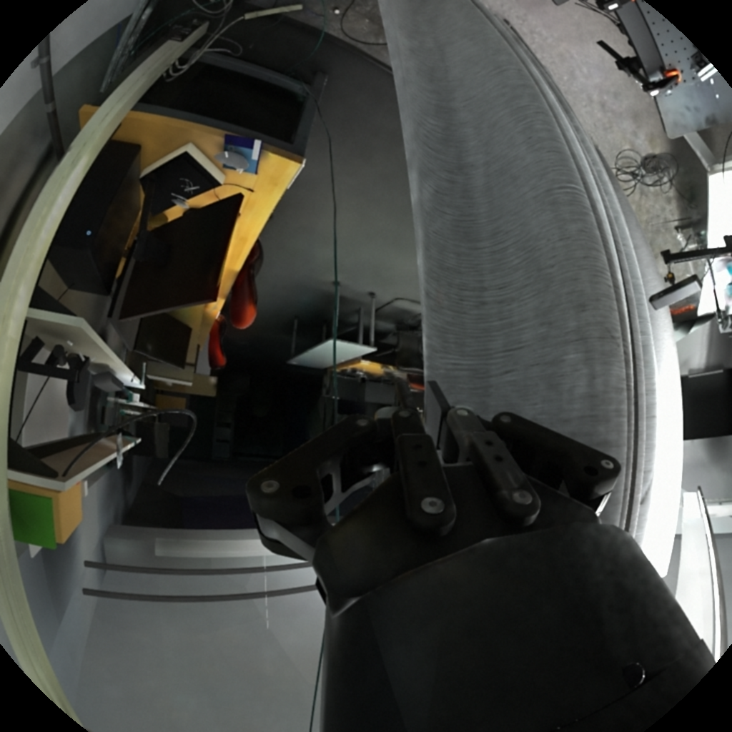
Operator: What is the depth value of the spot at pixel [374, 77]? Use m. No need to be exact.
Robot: 1.15 meters
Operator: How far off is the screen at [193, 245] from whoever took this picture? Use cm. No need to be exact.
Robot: 83 centimeters
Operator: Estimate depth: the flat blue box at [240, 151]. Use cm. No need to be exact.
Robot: 88 centimeters
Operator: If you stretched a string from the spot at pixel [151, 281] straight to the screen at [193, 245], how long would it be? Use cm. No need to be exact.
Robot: 21 centimeters
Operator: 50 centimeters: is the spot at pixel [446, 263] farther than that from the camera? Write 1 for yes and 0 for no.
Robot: 0
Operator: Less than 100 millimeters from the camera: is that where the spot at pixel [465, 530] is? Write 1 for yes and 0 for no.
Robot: 1
